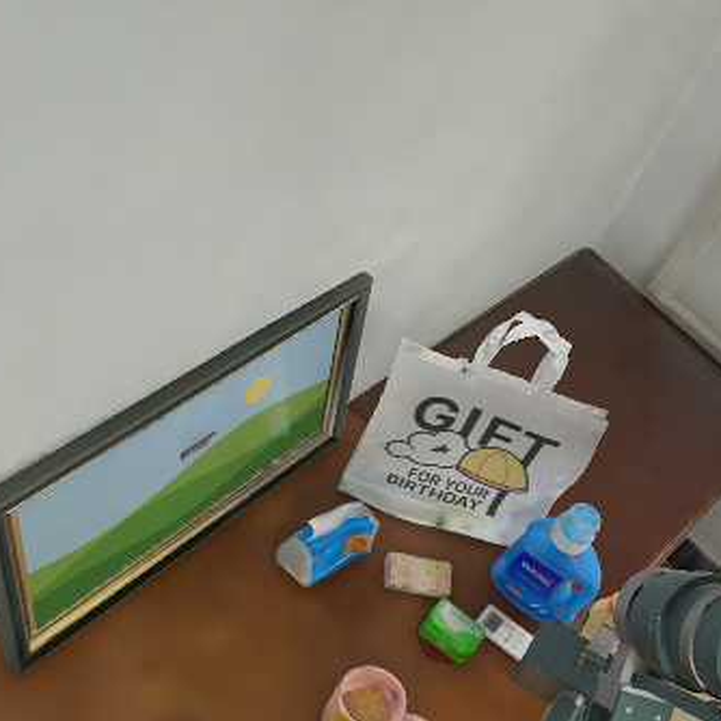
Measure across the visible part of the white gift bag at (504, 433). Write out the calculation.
True size ≈ 33.1 cm
Opposite edges: (386, 381), (584, 469)
Apparent size = sqrt((584 - 386)^2 + (469 - 381)^2) = 217 px
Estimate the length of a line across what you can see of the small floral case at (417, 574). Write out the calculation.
True size ≈ 10.9 cm
Opposite edges: (384, 568), (450, 581)
Apparent size = sqrt((450 - 384)^2 + (581 - 568)^2) = 67 px
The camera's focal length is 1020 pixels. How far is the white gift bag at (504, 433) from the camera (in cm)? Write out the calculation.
Depth = focal length * true size / apparent size = 1020 * 33.1 / 217 = 155.6 cm
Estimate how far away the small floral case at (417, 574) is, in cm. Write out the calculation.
Depth = focal length * true size / apparent size = 1020 * 10.9 / 67 = 165.9 cm
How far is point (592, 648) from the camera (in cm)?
124.4
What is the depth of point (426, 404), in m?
1.480
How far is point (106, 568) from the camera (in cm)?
138.3
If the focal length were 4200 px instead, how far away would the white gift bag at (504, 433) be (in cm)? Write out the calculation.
Depth = focal length * true size / apparent size = 4200 * 33.1 / 217 = 640.6 cm
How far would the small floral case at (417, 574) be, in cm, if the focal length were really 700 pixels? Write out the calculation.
Depth = focal length * true size / apparent size = 700 * 10.9 / 67 = 113.9 cm
